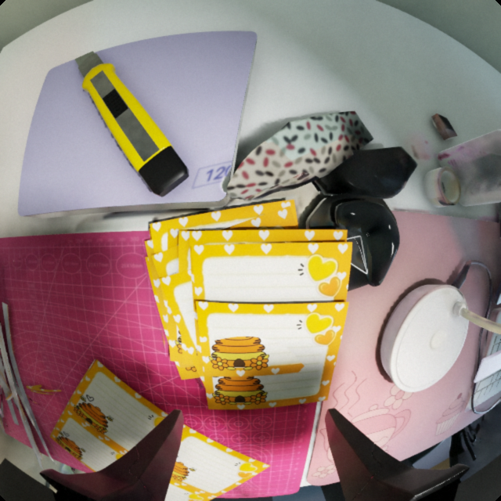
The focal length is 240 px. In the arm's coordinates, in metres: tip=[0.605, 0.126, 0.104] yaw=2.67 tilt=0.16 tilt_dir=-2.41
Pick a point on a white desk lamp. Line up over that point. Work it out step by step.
White desk lamp: at (405, 349)
Going straight down, the gripper lands at: (249, 373)
Gap right in the picture ≈ 0.117 m
Gap up in the picture ≈ 0.013 m
Picture right, in the arm's axes = (cos(yaw), sin(yaw)) = (cos(2.67), sin(2.67)) = (-0.891, 0.454)
Picture up, in the arm's axes = (-sin(yaw), cos(yaw)) = (-0.454, -0.891)
Move = gap right × picture right + gap up × picture up = 0.117 × (-0.891, 0.454) + 0.013 × (-0.454, -0.891) = (-0.110, 0.042) m
Goal = tip + move = (0.605, 0.126) + (-0.110, 0.042) = (0.495, 0.168) m
Distance to move = √((-0.110)² + 0.042²) = 0.118 m
Lined up to begin with (within 0.02 m)? 0.118 ≥ 0.02, so no
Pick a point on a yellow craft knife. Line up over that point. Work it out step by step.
Yellow craft knife: at (106, 88)
Going straight down, the gripper lands at: (249, 373)
Gap right in the picture ≈ -0.093 m
Gap up in the picture ≈ 0.193 m
Picture right, in the arm's axes = (cos(yaw), sin(yaw)) = (cos(2.67), sin(2.67)) = (-0.891, 0.454)
Picture up, in the arm's axes = (-sin(yaw), cos(yaw)) = (-0.454, -0.891)
Move = gap right × picture right + gap up × picture up = -0.093 × (-0.891, 0.454) + 0.193 × (-0.454, -0.891) = (-0.005, -0.214) m
Goal = tip + move = (0.605, 0.126) + (-0.005, -0.214) = (0.600, -0.088) m
Distance to move = √((-0.005)² + (-0.214)²) = 0.214 m
Lined up to begin with (within 0.02 m)? 0.214 ≥ 0.02, so no
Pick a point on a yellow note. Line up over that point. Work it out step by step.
Yellow note: at (317, 351)
Going straight down, the gripper lands at: (249, 373)
Gap right in the picture ≈ 0.048 m
Gap up in the picture ≈ 0.016 m
Picture right, in the arm's axes = (cos(yaw), sin(yaw)) = (cos(2.67), sin(2.67)) = (-0.891, 0.454)
Picture up, in the arm's axes = (-sin(yaw), cos(yaw)) = (-0.454, -0.891)
Move = gap right × picture right + gap up × picture up = 0.048 × (-0.891, 0.454) + 0.016 × (-0.454, -0.891) = (-0.050, 0.008) m
Goal = tip + move = (0.605, 0.126) + (-0.050, 0.008) = (0.555, 0.134) m
Distance to move = √((-0.050)² + 0.008²) = 0.051 m
Lined up to begin with (within 0.02 m)? 0.051 ≥ 0.02, so no
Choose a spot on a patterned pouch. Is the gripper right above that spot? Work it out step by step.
Patterned pouch: at (326, 141)
Going straight down, the gripper lands at: (249, 373)
Gap right in the picture ≈ 0.048 m
Gap up in the picture ≈ 0.156 m
Picture right, in the arm's axes = (cos(yaw), sin(yaw)) = (cos(2.67), sin(2.67)) = (-0.891, 0.454)
Picture up, in the arm's axes = (-sin(yaw), cos(yaw)) = (-0.454, -0.891)
Move = gap right × picture right + gap up × picture up = 0.048 × (-0.891, 0.454) + 0.156 × (-0.454, -0.891) = (-0.114, -0.117) m
Goal = tip + move = (0.605, 0.126) + (-0.114, -0.117) = (0.491, 0.009) m
Distance to move = √((-0.114)² + (-0.117)²) = 0.163 m
Lined up (within 0.02 m)? 0.163 ≥ 0.02, so no
